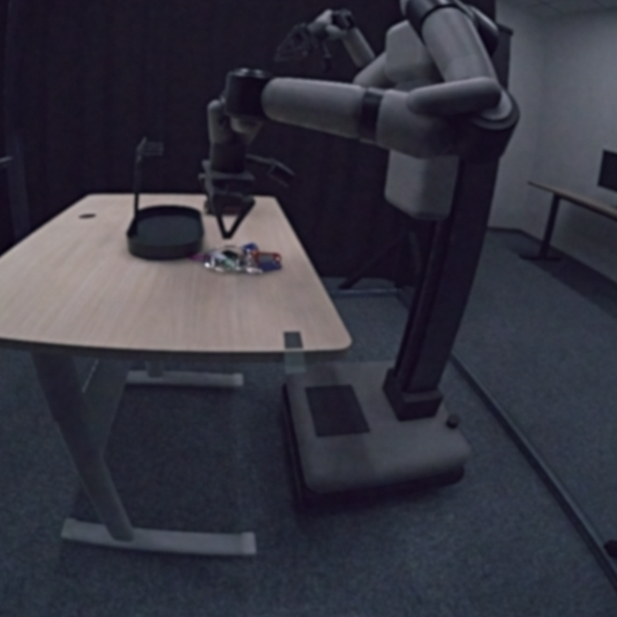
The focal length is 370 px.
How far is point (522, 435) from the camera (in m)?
0.985
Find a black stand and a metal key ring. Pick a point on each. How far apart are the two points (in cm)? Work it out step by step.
Black stand: pixel (177, 239), depth ≈ 73.1 cm
Metal key ring: pixel (265, 266), depth ≈ 61.7 cm
Offset in the image plane ≈ 18.5 cm
Depth offset = 73.1 - 61.7 = 11.4 cm
Total distance = √(offset in the image plane² + depth offset²) = √(18.5² + 11.4²) = 21.7 cm
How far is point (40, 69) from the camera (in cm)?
167.4
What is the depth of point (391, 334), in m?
1.722
